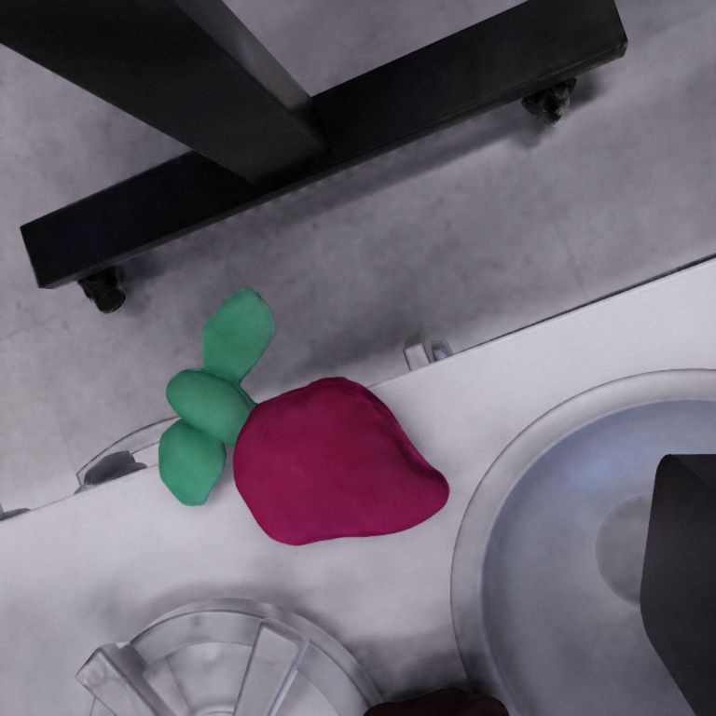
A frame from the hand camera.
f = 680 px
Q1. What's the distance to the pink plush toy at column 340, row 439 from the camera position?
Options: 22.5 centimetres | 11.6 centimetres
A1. 22.5 centimetres

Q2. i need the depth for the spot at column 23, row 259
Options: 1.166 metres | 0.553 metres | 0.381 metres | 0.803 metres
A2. 0.803 metres

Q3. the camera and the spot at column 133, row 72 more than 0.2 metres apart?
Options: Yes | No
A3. Yes

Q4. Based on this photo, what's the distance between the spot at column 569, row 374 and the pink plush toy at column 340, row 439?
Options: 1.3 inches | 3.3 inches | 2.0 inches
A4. 3.3 inches

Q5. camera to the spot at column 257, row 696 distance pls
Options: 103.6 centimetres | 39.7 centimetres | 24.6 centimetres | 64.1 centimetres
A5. 24.6 centimetres

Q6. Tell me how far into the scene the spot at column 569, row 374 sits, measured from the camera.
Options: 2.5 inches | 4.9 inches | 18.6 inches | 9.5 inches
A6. 9.5 inches

